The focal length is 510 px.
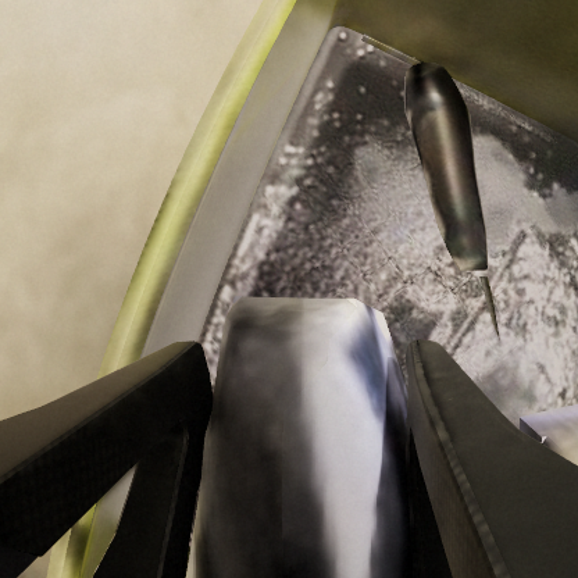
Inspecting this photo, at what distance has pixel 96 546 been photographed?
0.515 ft

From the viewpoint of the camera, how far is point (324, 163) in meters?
0.287

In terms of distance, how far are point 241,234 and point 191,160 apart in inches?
5.61

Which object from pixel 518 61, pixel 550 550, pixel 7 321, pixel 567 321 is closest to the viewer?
pixel 550 550

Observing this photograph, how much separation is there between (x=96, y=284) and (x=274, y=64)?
0.602 ft

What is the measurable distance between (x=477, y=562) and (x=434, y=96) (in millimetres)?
288

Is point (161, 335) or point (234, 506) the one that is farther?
point (161, 335)

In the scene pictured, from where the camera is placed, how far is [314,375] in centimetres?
6.3

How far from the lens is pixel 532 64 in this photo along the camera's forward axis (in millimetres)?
247

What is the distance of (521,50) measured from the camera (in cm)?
24.0

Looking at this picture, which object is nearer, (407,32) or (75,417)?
(75,417)

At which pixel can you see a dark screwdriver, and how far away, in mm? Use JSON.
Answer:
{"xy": [453, 157], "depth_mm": 281}

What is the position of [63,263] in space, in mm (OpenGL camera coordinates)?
(-136, 12, -288)

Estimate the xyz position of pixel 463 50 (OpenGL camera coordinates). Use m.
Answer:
(0.100, 0.140, -0.263)

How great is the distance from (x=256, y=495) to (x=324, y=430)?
0.46 inches

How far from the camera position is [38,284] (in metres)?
0.286

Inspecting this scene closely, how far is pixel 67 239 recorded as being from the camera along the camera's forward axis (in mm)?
288

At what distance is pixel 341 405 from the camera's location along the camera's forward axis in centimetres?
6.5
